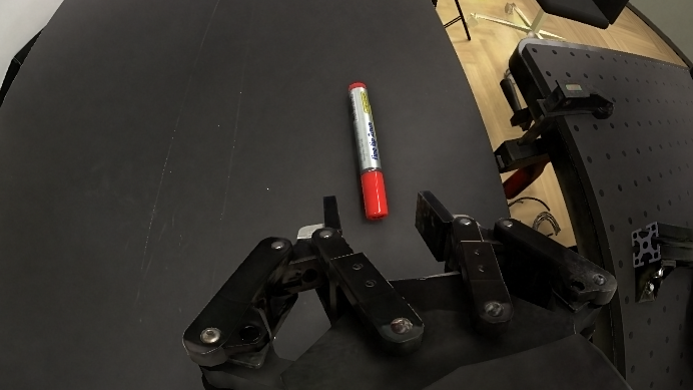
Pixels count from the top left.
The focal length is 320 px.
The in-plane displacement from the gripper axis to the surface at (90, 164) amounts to 27.2 cm left and 1.1 cm down.
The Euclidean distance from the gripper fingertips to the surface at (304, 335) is 11.8 cm.
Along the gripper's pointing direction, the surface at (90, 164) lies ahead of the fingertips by 11.6 cm.
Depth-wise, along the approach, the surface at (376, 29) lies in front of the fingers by 23.0 cm.
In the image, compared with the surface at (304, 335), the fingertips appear higher.
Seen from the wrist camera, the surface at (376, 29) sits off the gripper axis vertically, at 12.0 cm up.
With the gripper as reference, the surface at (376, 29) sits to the right.
